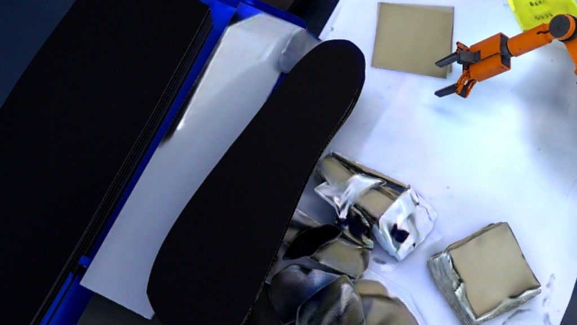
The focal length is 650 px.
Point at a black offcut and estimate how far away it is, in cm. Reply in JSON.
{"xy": [324, 235], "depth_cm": 146.2}
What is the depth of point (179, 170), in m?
1.558
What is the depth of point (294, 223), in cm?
150.9
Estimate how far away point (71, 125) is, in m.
1.545
